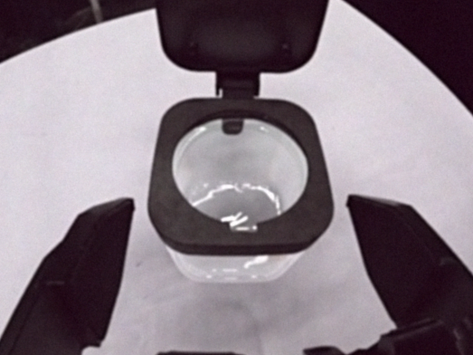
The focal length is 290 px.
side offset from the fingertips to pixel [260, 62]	1.0 cm right.
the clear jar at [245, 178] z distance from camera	19.7 cm.
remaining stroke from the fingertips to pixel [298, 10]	4.0 cm.
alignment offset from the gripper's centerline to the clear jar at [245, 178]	0.8 cm right, 3.5 cm down.
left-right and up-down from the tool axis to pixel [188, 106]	2.5 cm left, 2.6 cm up.
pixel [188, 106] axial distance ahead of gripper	4.5 cm.
